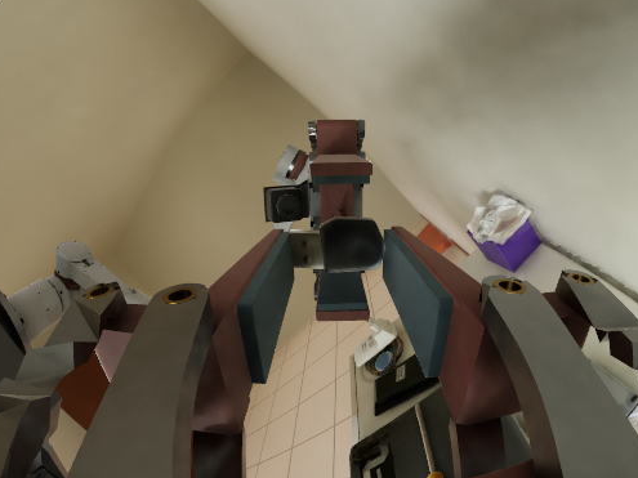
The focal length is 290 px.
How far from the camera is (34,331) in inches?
12.81

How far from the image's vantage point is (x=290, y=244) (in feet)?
0.341

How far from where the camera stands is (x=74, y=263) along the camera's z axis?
1.425 feet

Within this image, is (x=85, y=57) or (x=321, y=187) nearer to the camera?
(x=321, y=187)

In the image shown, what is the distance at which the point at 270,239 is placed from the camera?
0.306ft

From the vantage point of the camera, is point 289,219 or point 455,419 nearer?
point 455,419

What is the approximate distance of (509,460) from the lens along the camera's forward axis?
18.8cm

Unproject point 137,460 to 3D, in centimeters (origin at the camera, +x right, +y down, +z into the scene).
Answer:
(-1.3, 1.5, 1.4)

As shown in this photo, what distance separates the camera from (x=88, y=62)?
1098 millimetres

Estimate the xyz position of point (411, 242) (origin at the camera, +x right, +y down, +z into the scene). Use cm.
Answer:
(2.7, 0.1, 8.3)

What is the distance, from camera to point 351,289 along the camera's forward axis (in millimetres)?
122

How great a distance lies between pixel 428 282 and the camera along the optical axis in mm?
57

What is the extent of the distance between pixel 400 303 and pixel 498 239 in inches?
15.95

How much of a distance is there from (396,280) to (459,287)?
1.36 inches

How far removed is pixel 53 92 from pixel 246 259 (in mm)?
1947

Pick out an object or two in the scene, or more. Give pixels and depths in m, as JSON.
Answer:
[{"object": "crumpled white wrapping", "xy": [502, 220], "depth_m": 0.407}, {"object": "black laptop battery", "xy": [397, 392], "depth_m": 0.431}, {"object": "round coaster", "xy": [398, 347], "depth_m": 0.528}, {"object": "white plug charger", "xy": [364, 353], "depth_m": 0.571}, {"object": "yellow screwdriver", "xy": [438, 477], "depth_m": 0.226}]

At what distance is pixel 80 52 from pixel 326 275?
6.209 feet

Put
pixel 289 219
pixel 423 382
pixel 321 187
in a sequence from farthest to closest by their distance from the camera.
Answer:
pixel 423 382, pixel 289 219, pixel 321 187
